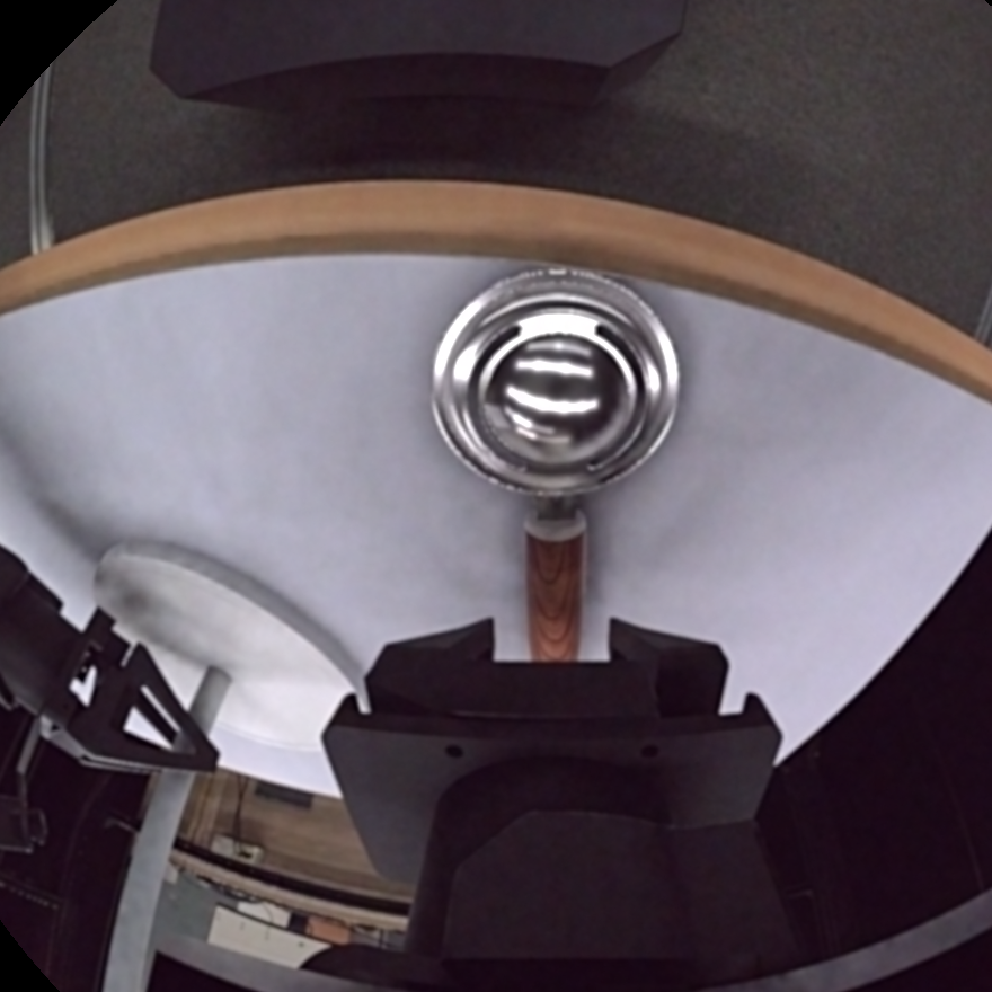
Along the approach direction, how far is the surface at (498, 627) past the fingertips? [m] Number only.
0.022
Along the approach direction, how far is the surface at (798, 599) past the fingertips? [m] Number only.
0.019
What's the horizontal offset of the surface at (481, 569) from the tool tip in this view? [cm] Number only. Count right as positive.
-2.9
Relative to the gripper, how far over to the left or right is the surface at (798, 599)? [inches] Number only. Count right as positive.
4.8
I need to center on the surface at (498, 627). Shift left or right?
left
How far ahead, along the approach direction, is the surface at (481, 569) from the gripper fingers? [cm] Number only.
0.8
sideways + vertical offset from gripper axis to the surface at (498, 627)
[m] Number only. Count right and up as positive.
-0.025, -0.010
